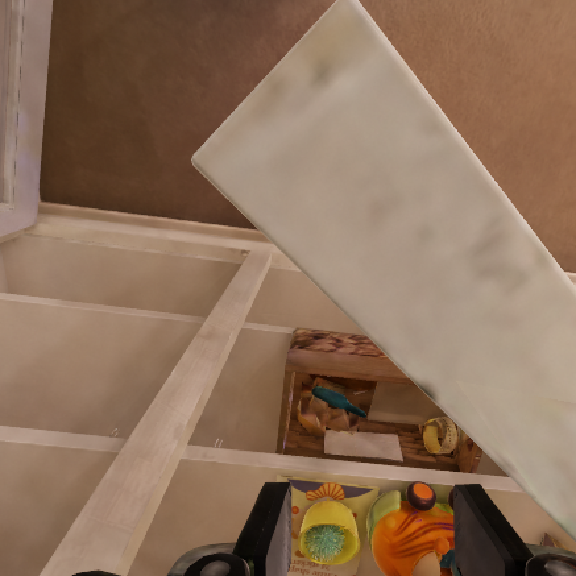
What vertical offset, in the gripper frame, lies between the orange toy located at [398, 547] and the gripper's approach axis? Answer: Just 165 millimeters down.
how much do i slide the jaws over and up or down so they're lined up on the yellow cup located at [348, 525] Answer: Correction is 4 millimeters to the left and 153 millimeters down.
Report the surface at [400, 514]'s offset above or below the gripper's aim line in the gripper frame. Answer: The TCP, moving up or down in the tool frame to center on the surface at [400, 514], needs to go 140 millimeters down.
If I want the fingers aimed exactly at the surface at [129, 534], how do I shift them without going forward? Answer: Jog 164 millimeters to the left and 109 millimeters down.
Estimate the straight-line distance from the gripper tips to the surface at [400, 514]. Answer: 324 millimeters from the fingertips.
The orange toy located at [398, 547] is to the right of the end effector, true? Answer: Yes.
